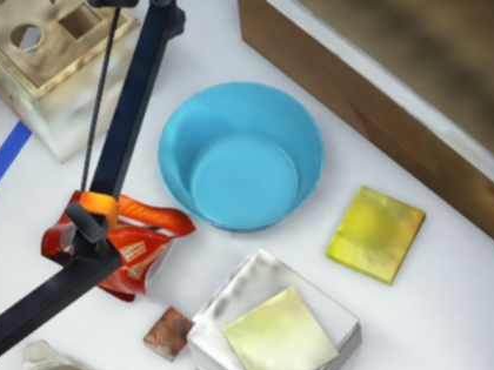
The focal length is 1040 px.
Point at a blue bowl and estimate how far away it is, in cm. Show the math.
Pixel: (228, 143)
Endpoints: (168, 118), (312, 191)
Apparent span = sqrt((312 - 168)^2 + (191 - 118)^2) = 161 px
Actual span: about 17.7 cm
Distance = focal length * actual span / apparent span = 1040 * 17.7 / 161 = 114.3 cm
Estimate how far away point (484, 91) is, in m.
1.026
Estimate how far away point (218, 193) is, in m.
1.166
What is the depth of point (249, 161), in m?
1.177
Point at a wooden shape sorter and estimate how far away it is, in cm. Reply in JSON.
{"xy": [51, 51], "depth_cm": 110.3}
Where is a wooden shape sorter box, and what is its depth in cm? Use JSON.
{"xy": [55, 127], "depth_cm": 113.8}
